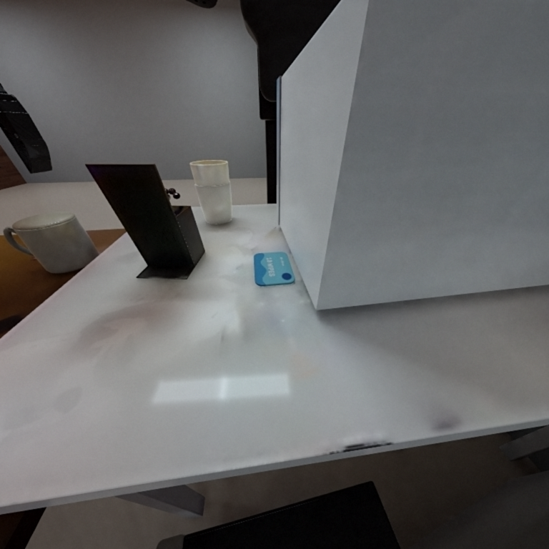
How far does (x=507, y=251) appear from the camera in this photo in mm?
223

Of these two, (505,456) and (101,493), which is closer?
(101,493)

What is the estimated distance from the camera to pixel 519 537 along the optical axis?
341 mm

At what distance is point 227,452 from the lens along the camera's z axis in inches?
5.59

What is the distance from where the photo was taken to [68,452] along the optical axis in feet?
0.469

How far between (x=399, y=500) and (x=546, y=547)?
1.479 ft

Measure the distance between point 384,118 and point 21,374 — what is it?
380 millimetres

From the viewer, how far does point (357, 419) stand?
15.8cm

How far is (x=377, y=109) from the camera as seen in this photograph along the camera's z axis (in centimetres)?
12.9

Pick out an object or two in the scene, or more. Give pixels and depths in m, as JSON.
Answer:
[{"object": "white cup", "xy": [214, 197], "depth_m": 0.444}, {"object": "blue sachet", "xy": [265, 262], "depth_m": 0.339}, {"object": "off-white mug", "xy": [69, 251], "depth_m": 0.362}, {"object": "off-white cup", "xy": [214, 174], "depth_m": 0.418}, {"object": "dark open box", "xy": [123, 188], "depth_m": 0.244}]

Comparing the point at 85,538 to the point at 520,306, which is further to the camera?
the point at 85,538

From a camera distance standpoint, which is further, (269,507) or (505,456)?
(505,456)

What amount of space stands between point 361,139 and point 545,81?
127 millimetres

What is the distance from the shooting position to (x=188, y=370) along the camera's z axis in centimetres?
19.1

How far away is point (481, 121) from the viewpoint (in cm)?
14.2

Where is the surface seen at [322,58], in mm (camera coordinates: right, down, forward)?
(39, -175, 160)

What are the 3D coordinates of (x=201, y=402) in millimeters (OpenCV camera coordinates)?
(-62, 110, 168)

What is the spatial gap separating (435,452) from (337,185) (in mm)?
1047
